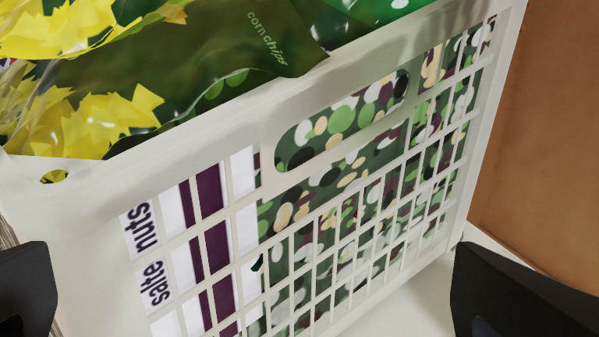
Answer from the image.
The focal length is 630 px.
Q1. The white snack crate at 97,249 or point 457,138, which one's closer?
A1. The white snack crate at 97,249 is closer to the camera.

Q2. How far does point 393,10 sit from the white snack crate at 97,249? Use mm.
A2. Estimated: 181 mm.

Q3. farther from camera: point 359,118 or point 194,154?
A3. Point 359,118 is the more distant one.

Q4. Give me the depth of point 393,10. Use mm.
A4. 313 mm, roughly.

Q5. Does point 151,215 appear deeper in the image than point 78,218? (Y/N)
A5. Y

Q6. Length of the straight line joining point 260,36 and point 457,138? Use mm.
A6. Estimated: 181 mm.

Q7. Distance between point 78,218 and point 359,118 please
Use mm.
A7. Estimated: 161 mm.

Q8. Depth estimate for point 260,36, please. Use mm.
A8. Point 260,36 sits about 272 mm away.

